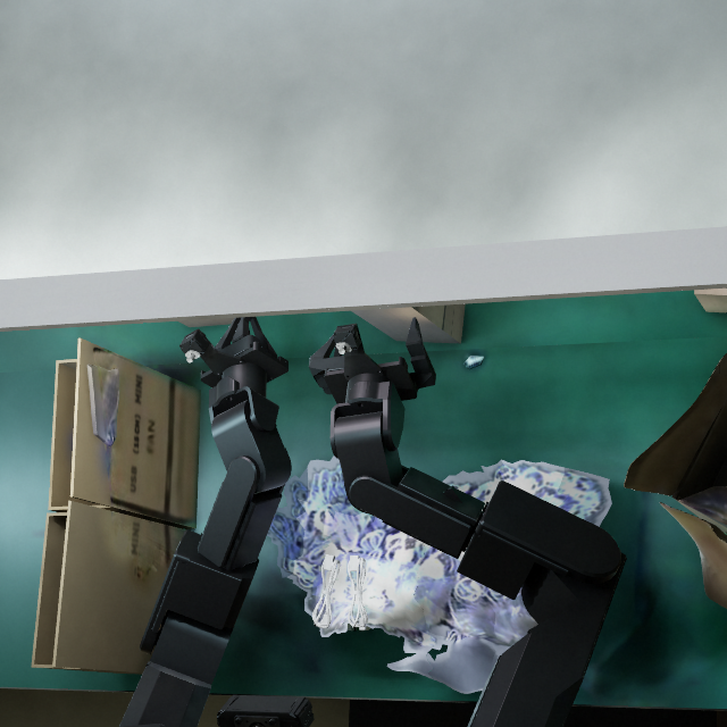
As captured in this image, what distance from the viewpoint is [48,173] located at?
6.117 ft

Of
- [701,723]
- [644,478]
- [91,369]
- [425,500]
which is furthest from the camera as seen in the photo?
[701,723]

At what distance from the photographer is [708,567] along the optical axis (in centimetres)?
191.2

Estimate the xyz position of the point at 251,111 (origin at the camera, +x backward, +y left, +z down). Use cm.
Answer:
(-178.5, 12.4, -27.8)

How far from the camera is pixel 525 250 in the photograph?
1.428 metres

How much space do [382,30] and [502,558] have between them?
613 mm

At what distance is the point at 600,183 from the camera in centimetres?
162.2

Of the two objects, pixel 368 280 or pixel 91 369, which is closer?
pixel 368 280

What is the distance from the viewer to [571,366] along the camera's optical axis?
2184mm

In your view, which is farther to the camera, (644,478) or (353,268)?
(644,478)

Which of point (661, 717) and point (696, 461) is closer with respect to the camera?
point (696, 461)

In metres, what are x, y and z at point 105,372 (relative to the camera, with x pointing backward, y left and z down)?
(-2.098, 0.336, 0.011)

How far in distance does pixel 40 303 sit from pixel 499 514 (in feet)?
1.942

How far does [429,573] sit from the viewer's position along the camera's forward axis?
207.1cm

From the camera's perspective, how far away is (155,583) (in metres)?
2.217

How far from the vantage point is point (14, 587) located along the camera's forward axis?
2.420 meters

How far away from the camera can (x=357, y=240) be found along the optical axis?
5.595 ft

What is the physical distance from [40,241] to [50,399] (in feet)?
2.155

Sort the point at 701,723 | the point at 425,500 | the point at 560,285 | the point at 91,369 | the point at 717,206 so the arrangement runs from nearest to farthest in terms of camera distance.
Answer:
the point at 560,285
the point at 717,206
the point at 425,500
the point at 91,369
the point at 701,723

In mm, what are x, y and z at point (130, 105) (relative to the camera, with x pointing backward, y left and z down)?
(-1844, 267, -295)

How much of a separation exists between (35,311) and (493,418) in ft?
2.625

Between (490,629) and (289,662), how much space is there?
324mm

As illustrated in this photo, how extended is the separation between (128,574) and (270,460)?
0.289 meters
